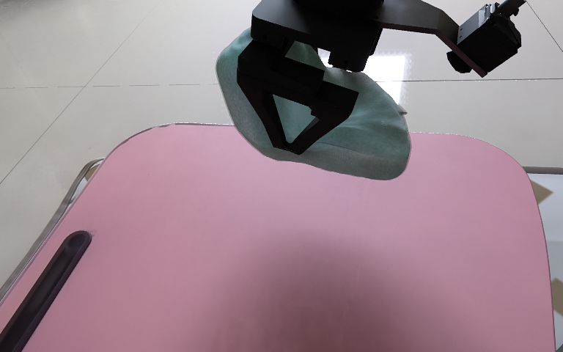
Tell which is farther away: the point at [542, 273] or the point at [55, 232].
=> the point at [55, 232]
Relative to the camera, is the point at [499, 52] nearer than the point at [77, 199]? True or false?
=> true
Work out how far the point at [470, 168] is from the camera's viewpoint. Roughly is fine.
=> around 13 in
